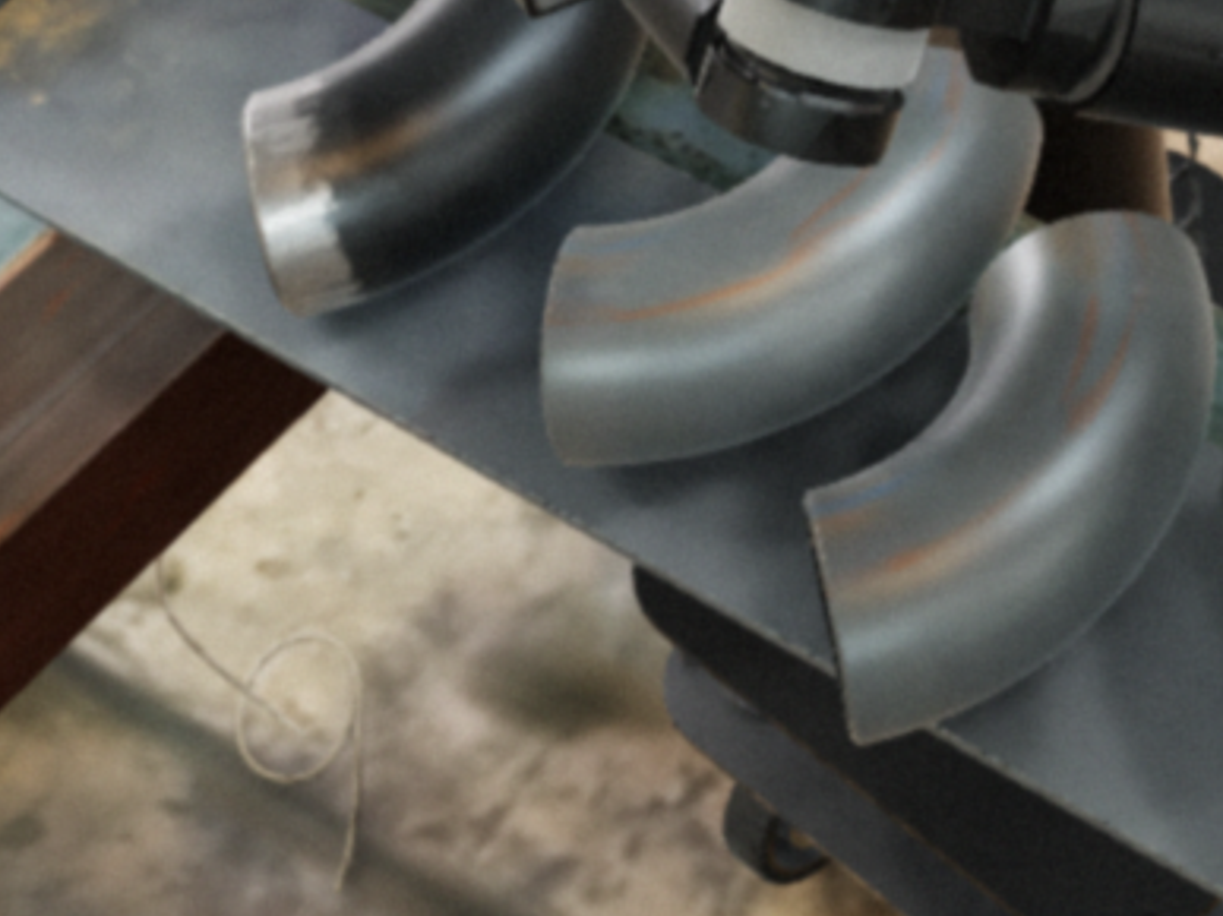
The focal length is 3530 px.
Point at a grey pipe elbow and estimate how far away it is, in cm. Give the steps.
Pixel: (959, 598)
Edge pixels: (936, 420), (1132, 577)
Apparent size = sqrt((1132 - 936)^2 + (577 - 420)^2) = 251 px
Actual size ≈ 10.8 cm
Depth = focal length * actual size / apparent size = 3530 * 10.8 / 251 = 151.9 cm
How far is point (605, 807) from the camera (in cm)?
295.7
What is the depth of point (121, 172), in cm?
181.2
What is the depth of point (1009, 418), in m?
1.513
